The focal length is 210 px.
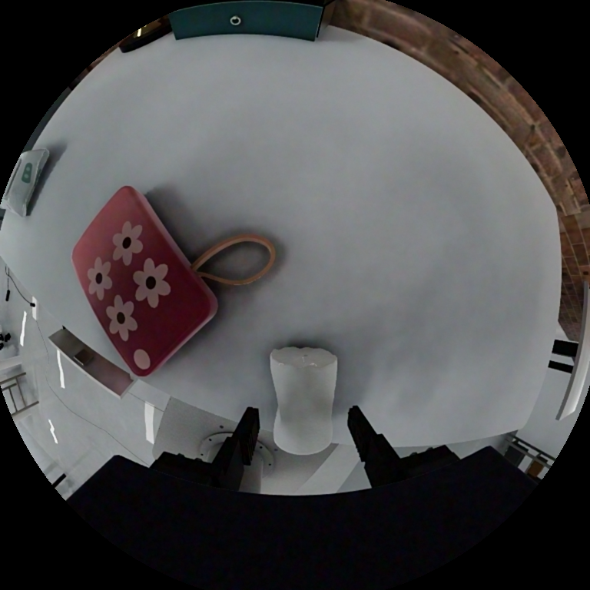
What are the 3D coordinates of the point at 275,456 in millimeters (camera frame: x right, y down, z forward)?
(-64, 525, 550)

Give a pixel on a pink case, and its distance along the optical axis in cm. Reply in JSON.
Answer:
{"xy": [131, 311], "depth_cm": 11.3}

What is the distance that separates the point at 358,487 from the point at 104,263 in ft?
5.247

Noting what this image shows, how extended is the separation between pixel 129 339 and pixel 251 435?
0.335ft

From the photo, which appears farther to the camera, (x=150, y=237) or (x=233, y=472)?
(x=150, y=237)

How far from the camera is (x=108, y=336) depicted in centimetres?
11.1

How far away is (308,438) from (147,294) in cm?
13.7

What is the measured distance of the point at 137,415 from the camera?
2.583 ft

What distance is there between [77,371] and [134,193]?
1445 millimetres

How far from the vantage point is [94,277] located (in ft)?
0.355

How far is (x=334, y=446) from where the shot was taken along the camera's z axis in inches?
22.41

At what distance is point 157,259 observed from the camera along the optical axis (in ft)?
0.376

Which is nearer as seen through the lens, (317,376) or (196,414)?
(317,376)

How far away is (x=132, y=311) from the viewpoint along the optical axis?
11.3cm

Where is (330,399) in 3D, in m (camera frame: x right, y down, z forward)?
(0.022, 0.064, 0.119)

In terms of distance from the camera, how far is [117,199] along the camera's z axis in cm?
10.9

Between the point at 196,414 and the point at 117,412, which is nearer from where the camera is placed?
the point at 196,414

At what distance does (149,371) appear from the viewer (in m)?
0.116
